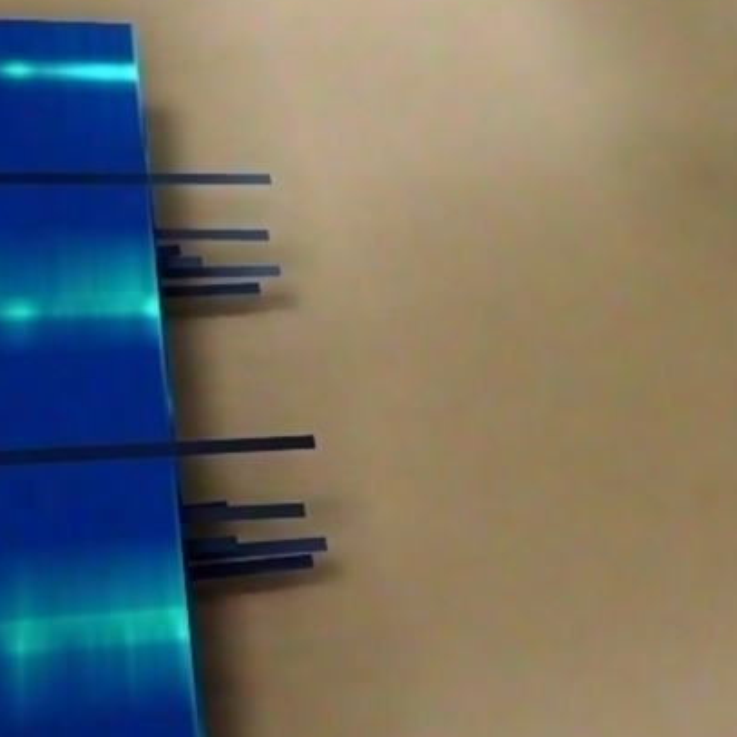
I'm wondering how far the spot at (107, 580) is from the spot at (201, 328). I need it in cm. 4.3 centimeters
the spot at (348, 259) vs the spot at (82, 386), which is further away the spot at (348, 259)
Let me know the depth of the spot at (209, 553). I need it in cm. 12.8 centimeters
Is the distance from the camera to the spot at (107, 580) smaller than the distance from the camera to the spot at (201, 328)? yes
I need the actual distance from the spot at (415, 404) to the spot at (209, 553), not the on-screen one. I need it in cm. 3.4 centimeters
What is the distance between the camera and the spot at (518, 674), in cm? 13.2 centimeters
Please give distance of the spot at (82, 386) from the spot at (518, 674). I need it in cm. 5.3 centimeters
How far away does the spot at (415, 404) sit from the point where this was shot, in cm? 15.0 centimeters
